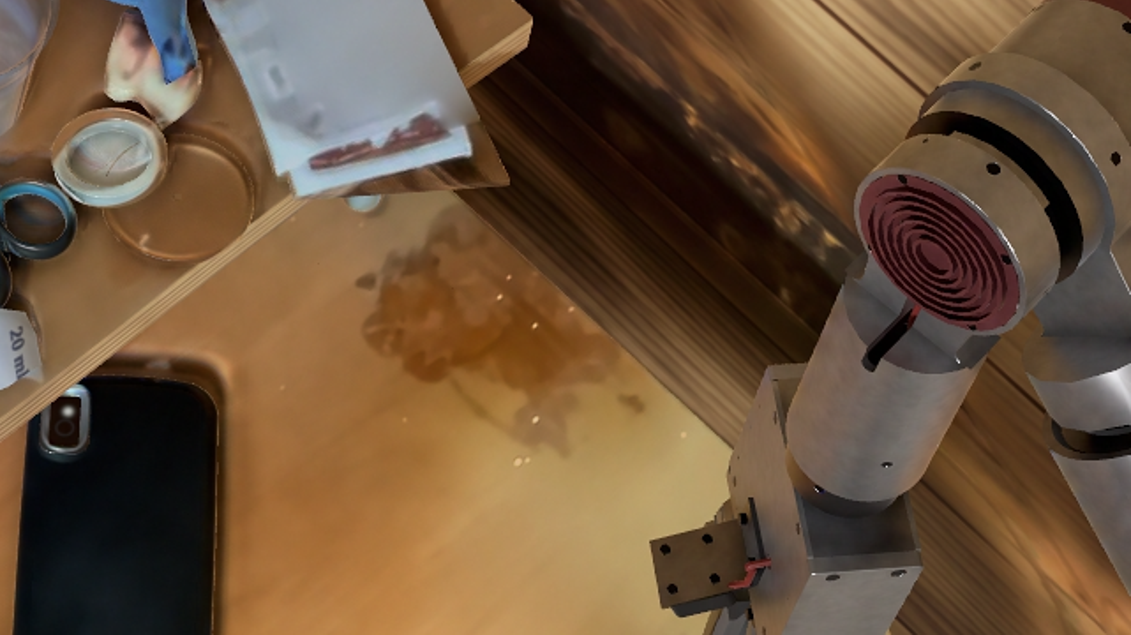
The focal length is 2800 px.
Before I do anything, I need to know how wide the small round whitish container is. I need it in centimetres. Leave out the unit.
4.5
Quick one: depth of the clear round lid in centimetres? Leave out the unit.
109.2
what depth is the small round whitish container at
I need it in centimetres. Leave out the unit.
110.8
